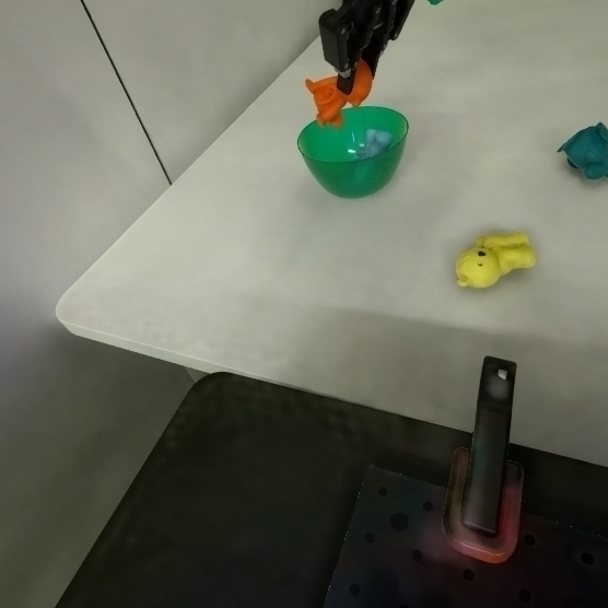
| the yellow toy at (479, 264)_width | 8.2cm |
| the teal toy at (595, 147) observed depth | 54.8cm |
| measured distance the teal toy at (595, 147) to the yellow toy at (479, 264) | 25.3cm |
